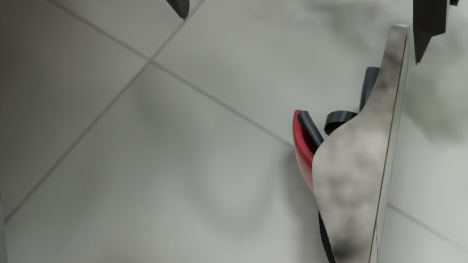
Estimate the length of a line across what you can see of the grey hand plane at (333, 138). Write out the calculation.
Actual span ≈ 5.8 cm
Opposite edges: (292, 132), (396, 148)
Span in pixels = √((396 − 292)² + (148 − 132)²) = 105 px
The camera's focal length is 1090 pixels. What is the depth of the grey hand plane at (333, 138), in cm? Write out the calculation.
Distance = focal length × actual span / span in pixels = 1090 × 5.8 / 105 = 60.2 cm
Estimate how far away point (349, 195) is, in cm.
55.0
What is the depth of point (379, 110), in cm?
57.5
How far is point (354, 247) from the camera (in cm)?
53.6
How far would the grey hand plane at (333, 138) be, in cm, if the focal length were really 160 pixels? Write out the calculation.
Distance = focal length × actual span / span in pixels = 160 × 5.8 / 105 = 8.8 cm
